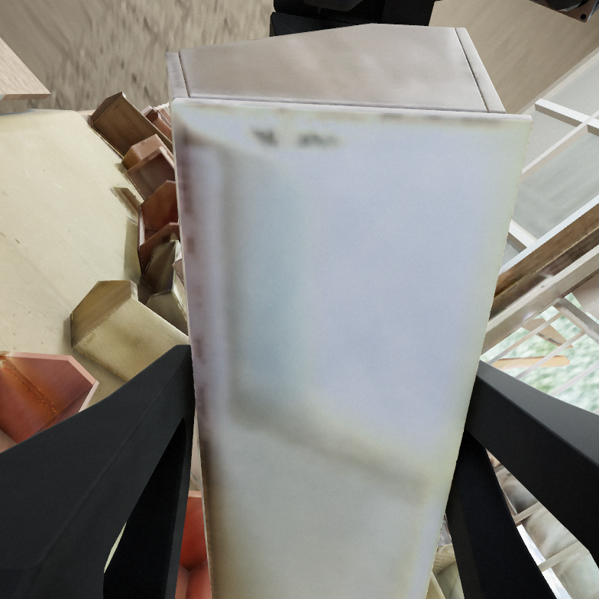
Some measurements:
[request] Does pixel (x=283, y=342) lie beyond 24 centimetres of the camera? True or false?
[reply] False.
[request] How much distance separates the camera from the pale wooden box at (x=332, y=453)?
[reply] 10.9 centimetres.
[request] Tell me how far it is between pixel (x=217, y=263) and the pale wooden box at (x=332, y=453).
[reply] 3.9 centimetres.
